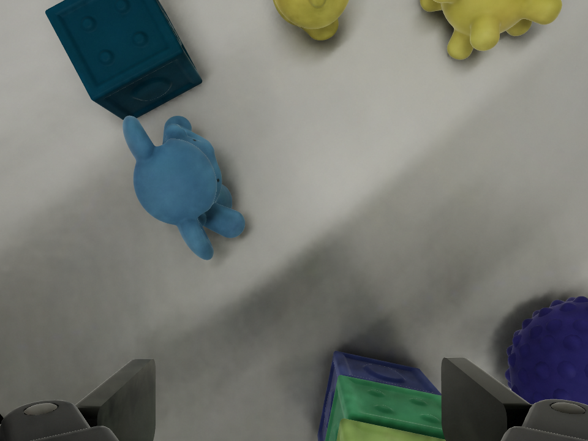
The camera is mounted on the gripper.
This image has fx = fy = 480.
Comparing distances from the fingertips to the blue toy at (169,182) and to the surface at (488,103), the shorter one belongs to the blue toy at (169,182).
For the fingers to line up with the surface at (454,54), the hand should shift 97 mm to the right.
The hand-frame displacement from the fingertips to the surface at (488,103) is 120 mm to the right, 123 mm up and 160 mm forward.
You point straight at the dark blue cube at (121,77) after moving 89 mm to the left and 123 mm up.
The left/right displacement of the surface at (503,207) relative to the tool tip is 129 mm to the right.
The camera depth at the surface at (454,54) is 291 mm.
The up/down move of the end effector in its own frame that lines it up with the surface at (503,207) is 58 mm up.
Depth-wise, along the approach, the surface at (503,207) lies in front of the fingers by 160 mm.
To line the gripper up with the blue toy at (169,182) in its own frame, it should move 56 mm to the left and 65 mm up.
